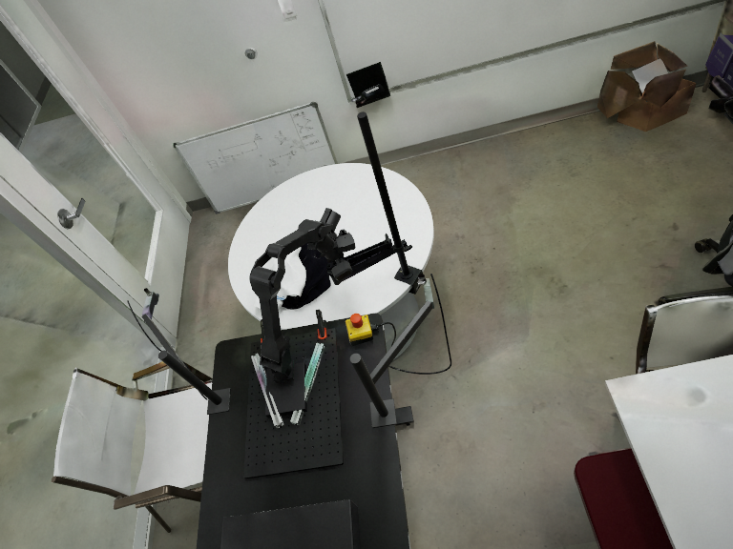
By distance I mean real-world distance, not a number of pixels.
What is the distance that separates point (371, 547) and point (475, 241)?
74.13 inches

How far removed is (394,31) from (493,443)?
2099 mm

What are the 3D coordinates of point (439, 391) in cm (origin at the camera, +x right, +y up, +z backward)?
(34.5, -55.3, -245.6)

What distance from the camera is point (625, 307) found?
2.494m

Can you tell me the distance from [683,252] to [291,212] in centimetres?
194.6

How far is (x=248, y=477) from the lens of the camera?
1540 mm

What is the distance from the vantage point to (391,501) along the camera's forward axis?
142.9cm

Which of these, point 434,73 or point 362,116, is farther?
point 434,73

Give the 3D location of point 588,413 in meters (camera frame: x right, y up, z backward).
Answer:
(0.962, -0.602, -2.252)

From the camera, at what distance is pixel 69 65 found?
2.544 metres

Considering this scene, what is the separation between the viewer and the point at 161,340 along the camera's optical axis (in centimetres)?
164.6

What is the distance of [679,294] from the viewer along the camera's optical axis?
2.380 meters

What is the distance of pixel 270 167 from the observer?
3.308 metres

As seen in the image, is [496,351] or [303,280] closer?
[303,280]

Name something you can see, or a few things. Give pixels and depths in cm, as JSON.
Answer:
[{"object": "yellow emergency stop box", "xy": [363, 335], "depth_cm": 168.6}, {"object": "white chair", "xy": [171, 440], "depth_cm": 217.6}, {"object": "black stand", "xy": [371, 153], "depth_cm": 149.6}]

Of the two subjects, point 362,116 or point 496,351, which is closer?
point 362,116

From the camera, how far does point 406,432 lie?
237.8cm

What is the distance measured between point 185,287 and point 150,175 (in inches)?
27.60
